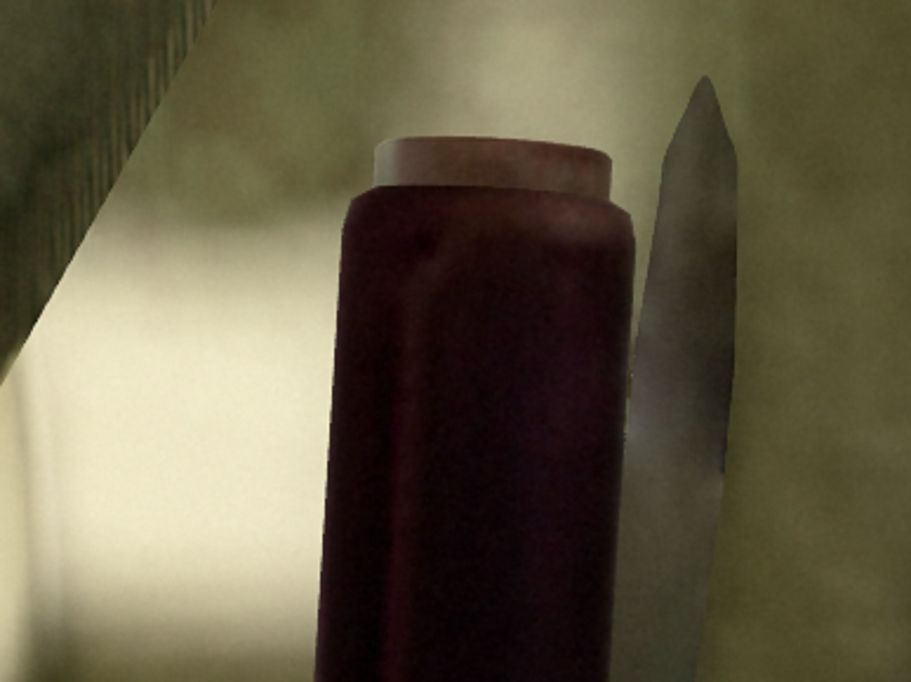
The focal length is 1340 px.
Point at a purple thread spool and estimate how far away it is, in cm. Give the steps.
Location: (495, 238)
Opposite edges: (325, 484), (621, 502)
Size in pixels = sqrt((621 - 325)^2 + (502 - 484)^2) = 297 px
Physical size ≈ 1.9 cm
Distance = focal length * physical size / size in pixels = 1340 * 1.9 / 297 = 8.6 cm
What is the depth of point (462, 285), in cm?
8.2
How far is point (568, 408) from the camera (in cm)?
8.3
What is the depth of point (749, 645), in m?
0.16
